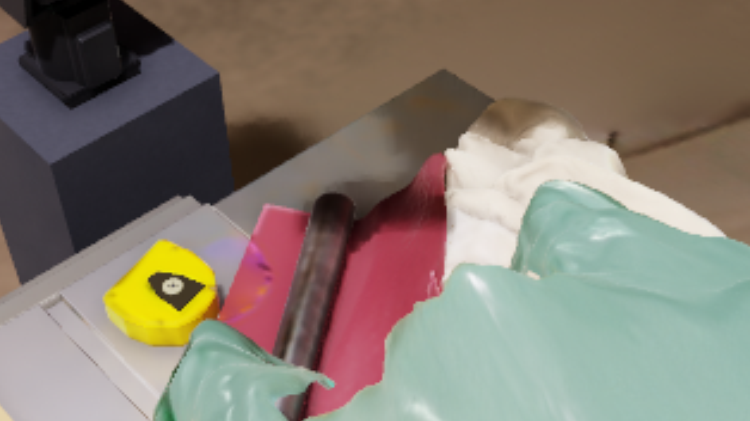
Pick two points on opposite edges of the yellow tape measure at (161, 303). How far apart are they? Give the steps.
True size ≈ 6.0 cm
Endpoints: (128, 337), (202, 263)
Size in pixels = √((202 - 128)² + (337 - 263)²) = 105 px
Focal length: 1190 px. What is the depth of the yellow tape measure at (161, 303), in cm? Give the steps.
Depth = focal length · true size / size in pixels = 1190 · 6.0 / 105 = 68.0 cm
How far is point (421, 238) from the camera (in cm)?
63.3
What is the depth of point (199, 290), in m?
0.666
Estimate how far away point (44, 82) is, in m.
0.821
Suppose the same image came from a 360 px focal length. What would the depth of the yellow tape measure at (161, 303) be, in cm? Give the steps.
Depth = focal length · true size / size in pixels = 360 · 6.0 / 105 = 20.6 cm
